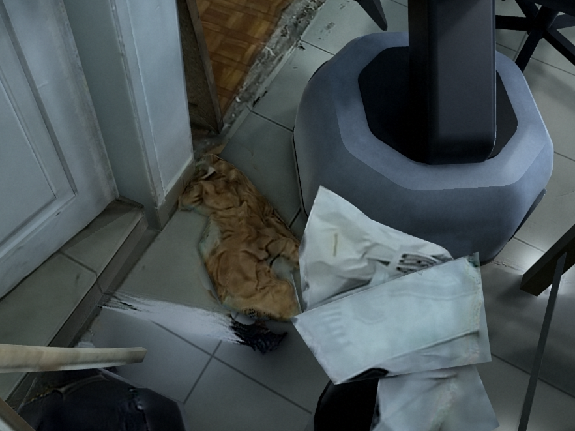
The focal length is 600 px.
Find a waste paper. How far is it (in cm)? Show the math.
Position in the image: (419, 321)
Edges: (317, 360), (484, 306)
Apparent span = √((484 − 317)² + (360 − 306)²) = 176 px
True span ≈ 24.8 cm
Distance from the camera = focal length × true span / apparent span = 600 × 24.8 / 176 = 84.5 cm
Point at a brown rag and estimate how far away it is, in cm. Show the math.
Position in the image: (240, 255)
Edges: (199, 253), (282, 220)
Apparent span = √((282 − 199)² + (253 − 220)²) = 89 px
True span ≈ 20.7 cm
Distance from the camera = focal length × true span / apparent span = 600 × 20.7 / 89 = 139.6 cm
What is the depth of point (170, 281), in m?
1.321
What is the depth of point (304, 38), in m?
1.725
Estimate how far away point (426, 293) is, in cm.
85.9
